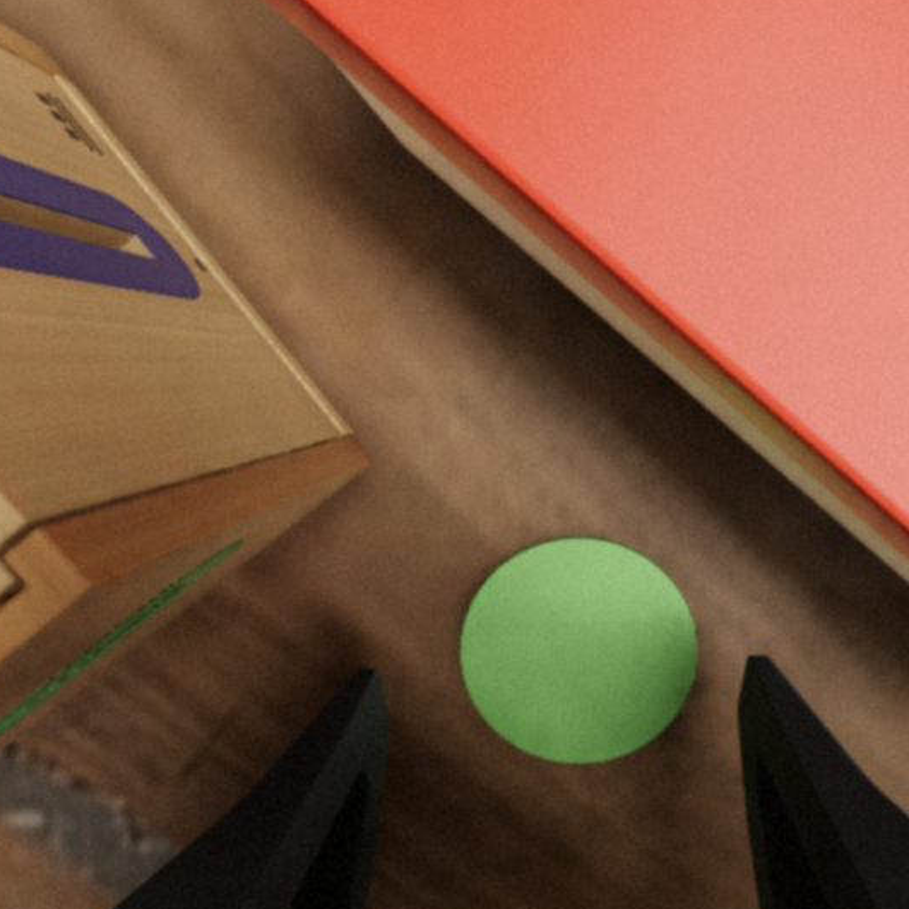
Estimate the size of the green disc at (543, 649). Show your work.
Real size ≈ 4.3 cm
Endpoints: (459, 649), (696, 649)
Size in the image = 696 − 459 = 237 px
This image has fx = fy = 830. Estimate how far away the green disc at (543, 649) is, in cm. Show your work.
Depth = focal length × real size ÷ size in the image = 830 × 4.3 ÷ 237 = 15.1 cm
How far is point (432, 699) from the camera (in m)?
0.157
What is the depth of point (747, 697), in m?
0.126
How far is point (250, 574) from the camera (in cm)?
15.1
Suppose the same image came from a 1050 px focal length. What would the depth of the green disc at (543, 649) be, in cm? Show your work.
Depth = focal length × real size ÷ size in the image = 1050 × 4.3 ÷ 237 = 19.1 cm
